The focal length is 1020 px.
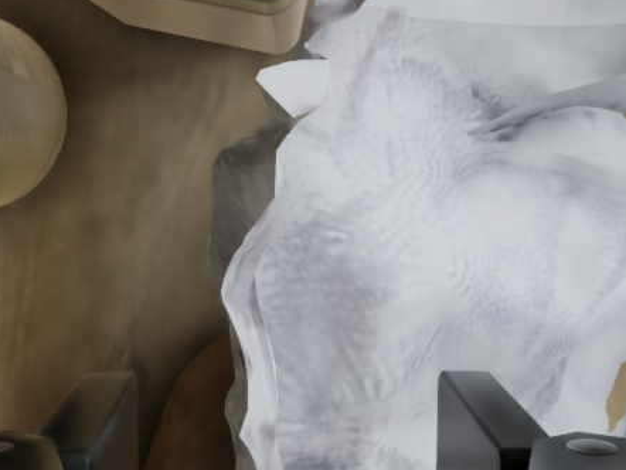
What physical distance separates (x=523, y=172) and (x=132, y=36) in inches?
3.84

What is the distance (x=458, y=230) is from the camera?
0.739ft

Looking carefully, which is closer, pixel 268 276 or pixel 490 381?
pixel 490 381

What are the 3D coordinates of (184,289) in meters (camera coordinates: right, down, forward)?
(-0.031, 0.013, 0.244)

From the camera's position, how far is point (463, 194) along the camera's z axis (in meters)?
0.238

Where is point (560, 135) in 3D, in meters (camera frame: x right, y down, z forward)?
(0.057, -0.023, 0.238)

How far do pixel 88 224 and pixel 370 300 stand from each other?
7.5 cm

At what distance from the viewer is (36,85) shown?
21.0 cm

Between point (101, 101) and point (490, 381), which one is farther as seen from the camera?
point (101, 101)

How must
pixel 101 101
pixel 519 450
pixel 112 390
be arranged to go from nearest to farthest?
1. pixel 519 450
2. pixel 112 390
3. pixel 101 101

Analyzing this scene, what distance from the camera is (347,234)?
0.698 ft

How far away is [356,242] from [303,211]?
13 millimetres

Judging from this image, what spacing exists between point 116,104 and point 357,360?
0.278 ft

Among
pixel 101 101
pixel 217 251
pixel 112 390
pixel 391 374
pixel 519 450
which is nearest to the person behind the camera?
pixel 519 450

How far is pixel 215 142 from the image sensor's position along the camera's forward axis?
241 millimetres

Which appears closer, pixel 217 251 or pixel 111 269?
pixel 217 251

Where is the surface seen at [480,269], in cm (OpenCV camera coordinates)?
(3.6, 0.7, 21.9)

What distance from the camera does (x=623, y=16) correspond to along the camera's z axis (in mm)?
230

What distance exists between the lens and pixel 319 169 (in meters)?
0.209

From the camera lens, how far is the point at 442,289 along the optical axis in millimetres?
210

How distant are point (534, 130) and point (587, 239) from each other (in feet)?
0.092

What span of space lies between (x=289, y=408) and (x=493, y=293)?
5.0cm

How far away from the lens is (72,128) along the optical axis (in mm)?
240
